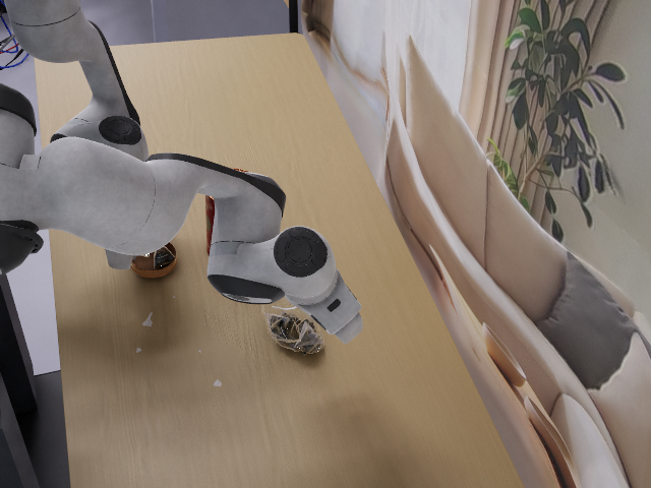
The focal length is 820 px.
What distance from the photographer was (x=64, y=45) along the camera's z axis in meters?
1.28

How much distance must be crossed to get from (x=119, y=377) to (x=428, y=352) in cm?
55.4

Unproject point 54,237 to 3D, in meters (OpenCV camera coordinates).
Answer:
(-0.541, -0.013, 1.643)

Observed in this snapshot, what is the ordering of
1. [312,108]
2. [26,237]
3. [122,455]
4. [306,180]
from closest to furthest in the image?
1. [26,237]
2. [122,455]
3. [306,180]
4. [312,108]

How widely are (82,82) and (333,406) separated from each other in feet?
3.57

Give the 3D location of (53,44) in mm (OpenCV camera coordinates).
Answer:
(-420, -309, 1271)

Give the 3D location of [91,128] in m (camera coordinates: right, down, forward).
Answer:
(-0.397, -0.196, 1.395)

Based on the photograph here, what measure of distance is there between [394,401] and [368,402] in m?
0.04

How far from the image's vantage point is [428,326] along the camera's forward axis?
155.6cm

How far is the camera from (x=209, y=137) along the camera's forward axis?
1.90 m

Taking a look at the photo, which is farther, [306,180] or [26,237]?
[306,180]

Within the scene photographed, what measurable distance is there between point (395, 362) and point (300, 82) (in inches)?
34.80

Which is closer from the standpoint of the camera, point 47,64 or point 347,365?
point 347,365

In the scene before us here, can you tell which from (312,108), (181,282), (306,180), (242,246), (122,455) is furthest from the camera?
(312,108)

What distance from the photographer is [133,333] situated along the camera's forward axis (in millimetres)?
1490

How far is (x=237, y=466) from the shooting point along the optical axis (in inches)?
52.01

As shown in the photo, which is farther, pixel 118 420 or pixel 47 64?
pixel 47 64

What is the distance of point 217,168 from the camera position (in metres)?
1.07

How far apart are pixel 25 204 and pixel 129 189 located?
0.352 feet

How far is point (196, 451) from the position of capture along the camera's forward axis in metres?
1.33

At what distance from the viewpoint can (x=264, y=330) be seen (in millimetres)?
1519

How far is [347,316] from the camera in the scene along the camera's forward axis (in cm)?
121.3

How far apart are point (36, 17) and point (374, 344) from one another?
794 mm
